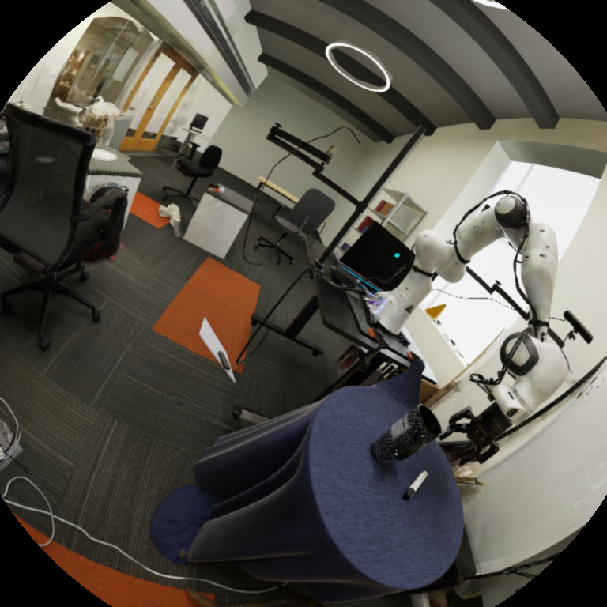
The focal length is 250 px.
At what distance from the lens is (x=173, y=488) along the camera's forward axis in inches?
27.27

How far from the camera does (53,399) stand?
1.917 ft

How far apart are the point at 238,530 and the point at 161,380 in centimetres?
86.8

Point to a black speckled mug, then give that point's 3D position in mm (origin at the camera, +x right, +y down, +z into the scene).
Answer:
(410, 441), at (221, 284, 422)

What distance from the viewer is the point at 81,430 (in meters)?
0.603

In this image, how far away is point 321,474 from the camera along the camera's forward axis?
14.87 inches

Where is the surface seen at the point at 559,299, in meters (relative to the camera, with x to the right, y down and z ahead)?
(1.745, -0.024, 1.031)

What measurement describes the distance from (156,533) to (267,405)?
958 millimetres

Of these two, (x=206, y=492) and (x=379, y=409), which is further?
(x=206, y=492)

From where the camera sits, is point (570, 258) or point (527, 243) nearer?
point (527, 243)

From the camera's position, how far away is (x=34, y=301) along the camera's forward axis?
75.3cm

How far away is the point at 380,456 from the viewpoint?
0.466 meters

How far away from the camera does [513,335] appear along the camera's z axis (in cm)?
40.9

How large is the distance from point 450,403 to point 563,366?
153.1 centimetres

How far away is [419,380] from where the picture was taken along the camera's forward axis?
77.3 centimetres

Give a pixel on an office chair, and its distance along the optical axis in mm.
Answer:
(46, 195), 473 mm

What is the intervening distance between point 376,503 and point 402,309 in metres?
0.650

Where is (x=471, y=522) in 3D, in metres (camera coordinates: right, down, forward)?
(0.862, 1.125, 0.691)

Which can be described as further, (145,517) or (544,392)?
(145,517)
